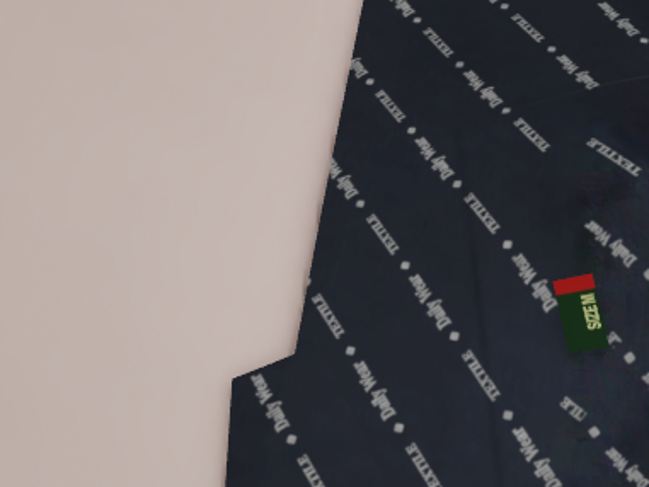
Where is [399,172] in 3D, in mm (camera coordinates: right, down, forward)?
(44, -41, 644)

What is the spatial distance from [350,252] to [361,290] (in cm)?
2.5

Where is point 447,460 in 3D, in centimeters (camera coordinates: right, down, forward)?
(6.2, 11.0, 56.2)

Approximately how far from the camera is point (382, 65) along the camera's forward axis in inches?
27.32

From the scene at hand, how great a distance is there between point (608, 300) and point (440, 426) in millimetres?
109

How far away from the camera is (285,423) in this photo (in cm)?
58.8

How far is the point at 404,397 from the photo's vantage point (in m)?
0.581

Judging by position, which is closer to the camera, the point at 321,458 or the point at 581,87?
the point at 321,458

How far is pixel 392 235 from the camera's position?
62.5 cm

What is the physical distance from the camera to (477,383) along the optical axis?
575mm

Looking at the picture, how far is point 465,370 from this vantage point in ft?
1.901

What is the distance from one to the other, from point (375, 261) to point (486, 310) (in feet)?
0.233

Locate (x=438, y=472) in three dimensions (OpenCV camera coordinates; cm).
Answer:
(5.8, 11.5, 56.1)

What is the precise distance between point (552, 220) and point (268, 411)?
18.2 cm

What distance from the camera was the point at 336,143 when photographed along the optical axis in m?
0.670

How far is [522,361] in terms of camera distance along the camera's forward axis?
1.880 ft

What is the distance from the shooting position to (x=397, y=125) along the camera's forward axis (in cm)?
66.4

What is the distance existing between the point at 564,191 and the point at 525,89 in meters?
0.083

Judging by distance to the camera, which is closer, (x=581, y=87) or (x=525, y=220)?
(x=525, y=220)

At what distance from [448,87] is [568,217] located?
0.126 m
